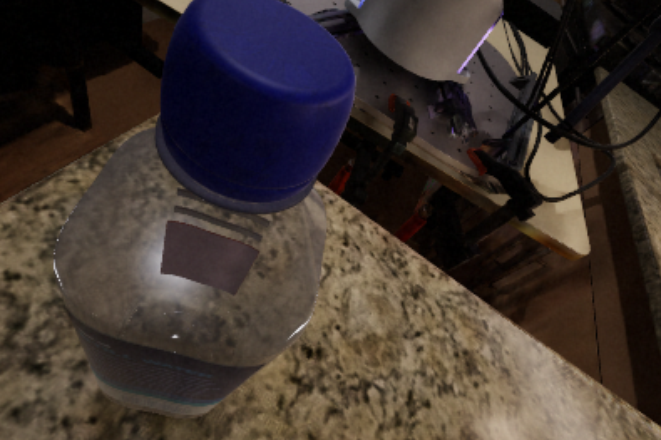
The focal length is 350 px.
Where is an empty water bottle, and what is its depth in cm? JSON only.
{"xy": [186, 261], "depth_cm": 6.8}
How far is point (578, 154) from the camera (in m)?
0.880
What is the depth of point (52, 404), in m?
0.161
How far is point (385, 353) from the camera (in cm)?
24.3
